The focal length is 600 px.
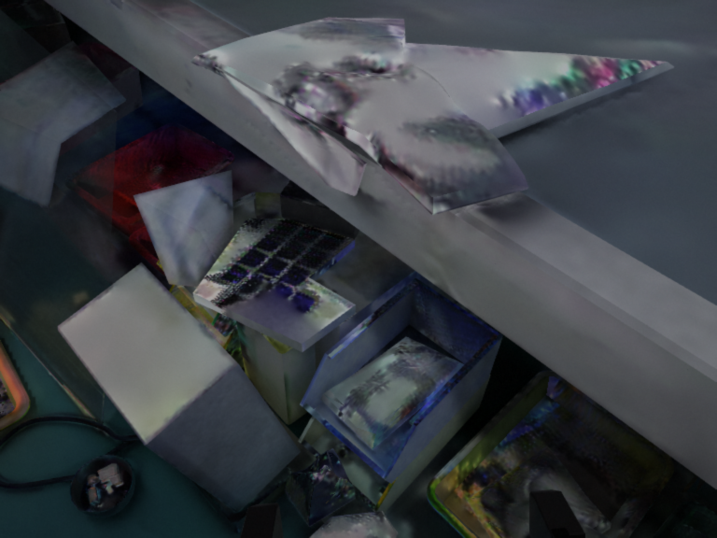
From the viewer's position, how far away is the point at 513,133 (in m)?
0.337

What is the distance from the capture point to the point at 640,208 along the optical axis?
0.970 ft

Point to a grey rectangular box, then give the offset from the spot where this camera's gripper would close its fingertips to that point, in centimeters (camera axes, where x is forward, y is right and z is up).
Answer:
(170, 356), offset (29.0, -15.8, 0.4)

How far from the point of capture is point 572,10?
455 millimetres

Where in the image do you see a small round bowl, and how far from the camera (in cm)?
(103, 480), 62.7 cm

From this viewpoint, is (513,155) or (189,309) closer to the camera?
(513,155)

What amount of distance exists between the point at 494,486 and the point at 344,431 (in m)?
0.175

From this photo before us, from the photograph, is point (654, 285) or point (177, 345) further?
point (177, 345)

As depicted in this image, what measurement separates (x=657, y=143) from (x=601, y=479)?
0.463 meters

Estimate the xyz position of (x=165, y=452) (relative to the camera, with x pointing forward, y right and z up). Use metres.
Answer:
(0.446, -0.143, -0.136)

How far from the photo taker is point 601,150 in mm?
329

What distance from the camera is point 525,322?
0.291 meters

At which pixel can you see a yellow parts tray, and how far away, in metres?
[16, 397], 0.678 metres

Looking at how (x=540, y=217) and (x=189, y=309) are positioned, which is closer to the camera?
(x=540, y=217)

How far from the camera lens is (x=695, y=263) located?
270 millimetres

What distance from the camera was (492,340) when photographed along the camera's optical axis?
2.008ft

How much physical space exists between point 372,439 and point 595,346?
1.189ft

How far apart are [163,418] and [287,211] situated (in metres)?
0.334

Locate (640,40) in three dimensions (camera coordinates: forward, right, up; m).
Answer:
(0.424, 0.200, 0.161)

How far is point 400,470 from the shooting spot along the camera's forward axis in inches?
22.94
